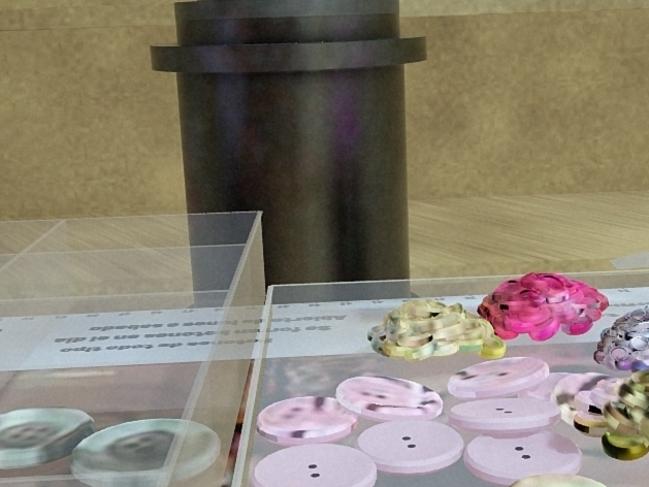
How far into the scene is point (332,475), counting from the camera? 7.7 inches
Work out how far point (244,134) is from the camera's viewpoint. 22.8 inches
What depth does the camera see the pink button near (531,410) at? 8.5 inches
